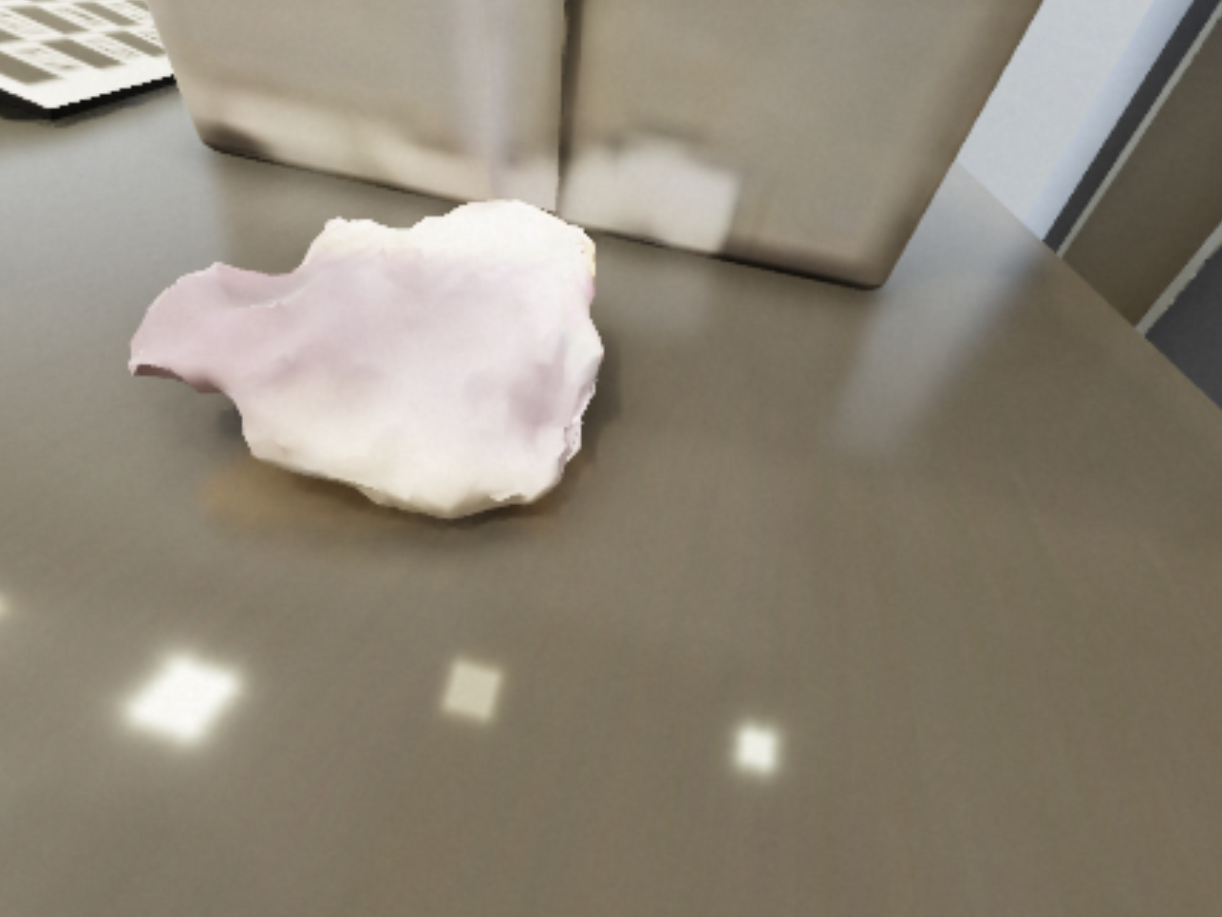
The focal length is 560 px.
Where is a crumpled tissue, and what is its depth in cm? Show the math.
Pixel: (320, 360)
Edge pixels: (198, 392), (600, 343)
Size in the image = √((600 - 198)² + (392 - 343)²) = 405 px
Actual size ≈ 5.7 cm
Depth = focal length · actual size / size in the image = 560 · 5.7 / 405 = 7.9 cm
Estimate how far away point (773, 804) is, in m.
0.059
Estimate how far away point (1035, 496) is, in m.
0.111
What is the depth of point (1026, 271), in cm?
23.4
